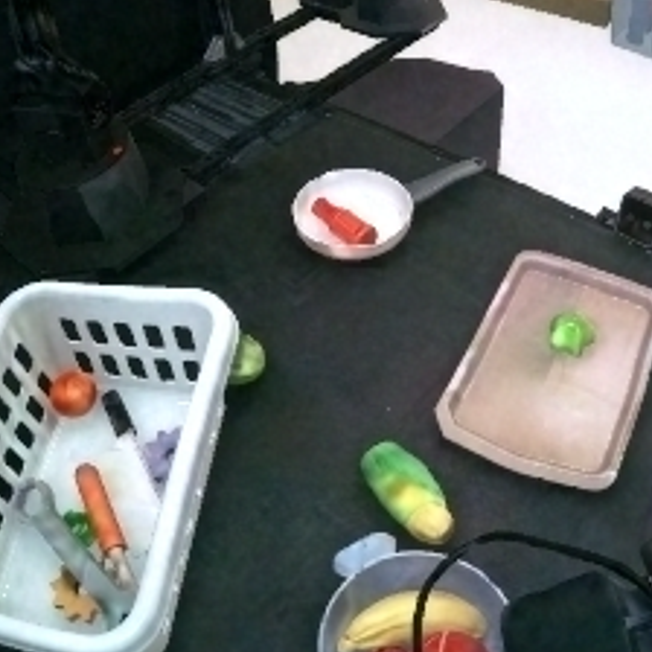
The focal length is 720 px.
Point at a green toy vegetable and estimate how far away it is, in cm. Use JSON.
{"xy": [400, 499], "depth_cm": 47.5}
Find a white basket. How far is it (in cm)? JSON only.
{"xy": [27, 574], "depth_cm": 47.1}
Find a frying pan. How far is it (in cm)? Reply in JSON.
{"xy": [368, 193], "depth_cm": 74.3}
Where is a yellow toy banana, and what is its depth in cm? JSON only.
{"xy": [371, 633], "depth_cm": 40.8}
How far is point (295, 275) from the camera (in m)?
0.68
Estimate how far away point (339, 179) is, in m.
0.74
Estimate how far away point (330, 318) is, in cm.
63.7
